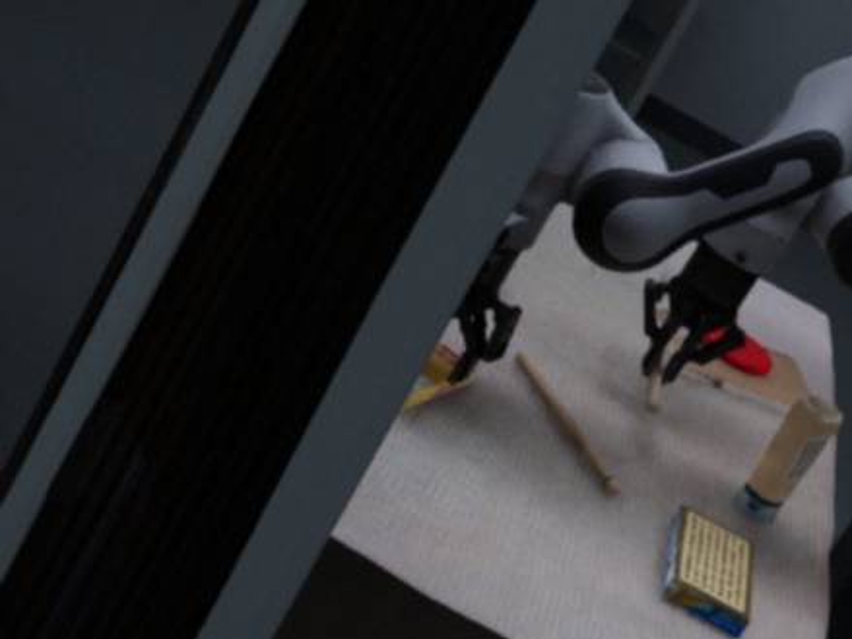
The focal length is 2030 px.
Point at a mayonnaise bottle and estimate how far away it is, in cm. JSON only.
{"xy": [800, 443], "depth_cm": 214.8}
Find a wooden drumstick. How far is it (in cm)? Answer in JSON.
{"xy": [600, 472], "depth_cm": 208.9}
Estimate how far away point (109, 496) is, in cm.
180.3
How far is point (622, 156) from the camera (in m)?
1.912
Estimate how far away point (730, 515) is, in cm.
218.6
